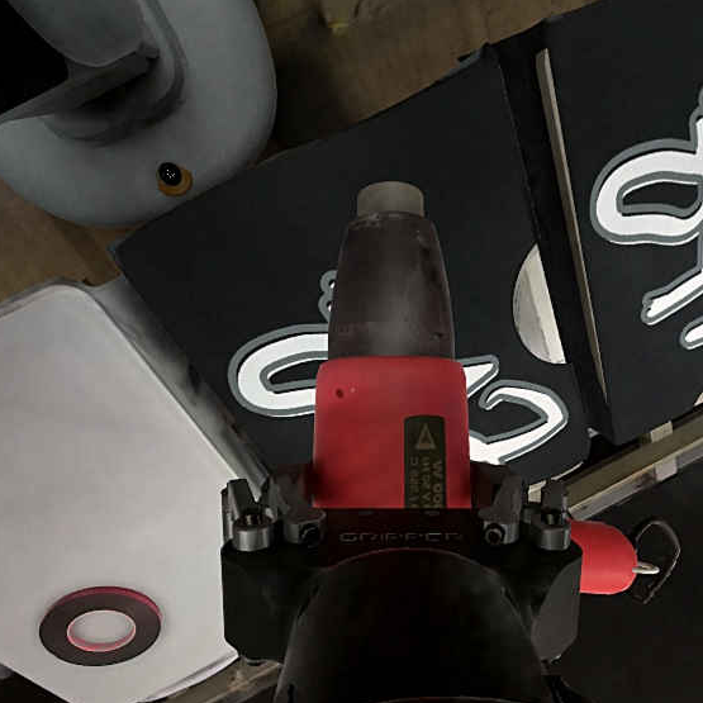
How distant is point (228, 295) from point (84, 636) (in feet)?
1.72

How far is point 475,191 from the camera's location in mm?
496

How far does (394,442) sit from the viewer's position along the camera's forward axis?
178 millimetres

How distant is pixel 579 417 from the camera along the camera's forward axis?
2.091 feet

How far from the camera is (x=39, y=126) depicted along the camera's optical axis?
0.86 meters

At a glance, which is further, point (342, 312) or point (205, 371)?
point (205, 371)

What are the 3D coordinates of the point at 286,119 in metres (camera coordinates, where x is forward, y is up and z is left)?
(1.155, 0.542, 0.145)

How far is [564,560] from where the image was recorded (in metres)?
0.10

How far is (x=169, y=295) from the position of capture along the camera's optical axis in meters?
0.48

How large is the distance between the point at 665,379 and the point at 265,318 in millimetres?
579

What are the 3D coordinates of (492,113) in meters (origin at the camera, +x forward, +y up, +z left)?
(0.471, 0.236, -0.144)

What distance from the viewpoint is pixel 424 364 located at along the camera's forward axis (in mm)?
186

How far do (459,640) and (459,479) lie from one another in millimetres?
131

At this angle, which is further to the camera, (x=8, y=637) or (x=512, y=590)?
(x=8, y=637)

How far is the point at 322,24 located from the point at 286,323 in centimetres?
90.8

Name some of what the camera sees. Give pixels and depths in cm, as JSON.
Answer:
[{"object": "heat gun cable", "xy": [650, 593], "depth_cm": 32.2}, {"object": "red heat gun", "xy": [400, 404], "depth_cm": 18.1}]

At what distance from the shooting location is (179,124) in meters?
0.89

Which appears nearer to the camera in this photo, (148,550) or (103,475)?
(103,475)
